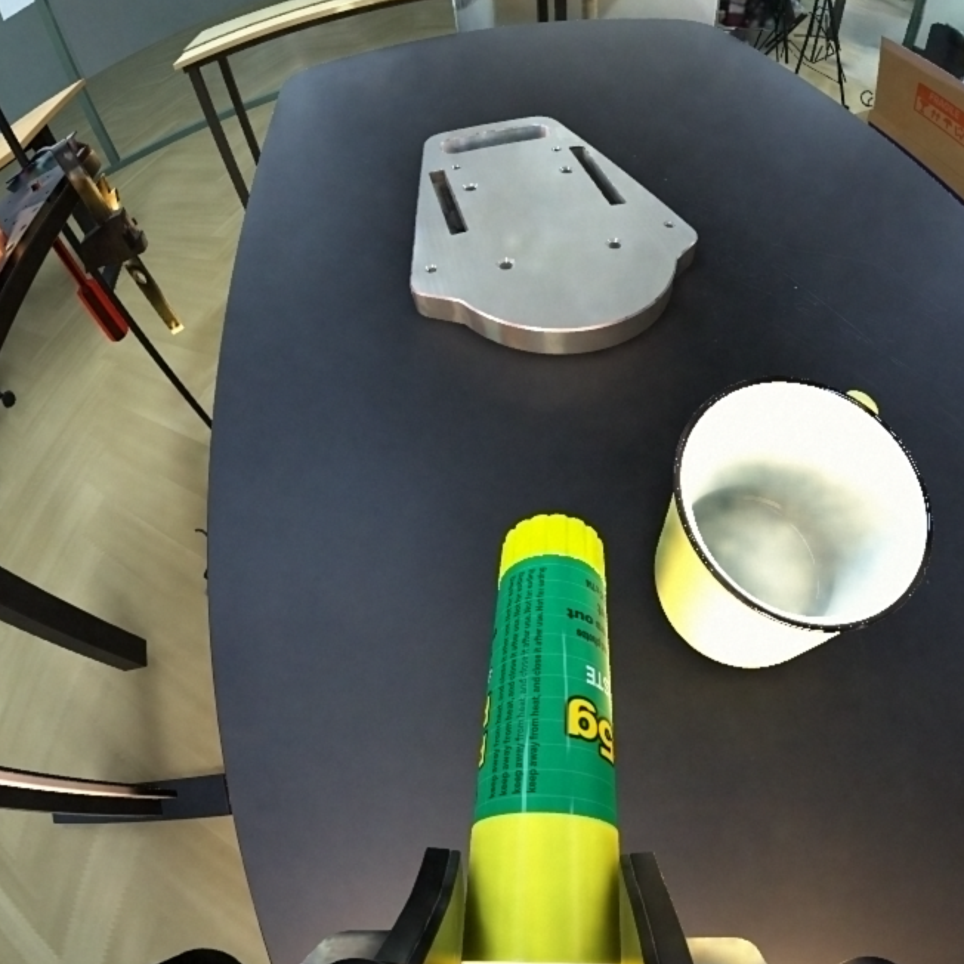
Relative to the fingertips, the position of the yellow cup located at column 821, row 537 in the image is higher.
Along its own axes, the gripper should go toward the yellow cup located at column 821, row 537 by 12.6 cm to the right and 7.3 cm up.
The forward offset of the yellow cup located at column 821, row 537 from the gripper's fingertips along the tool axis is 13.9 cm.
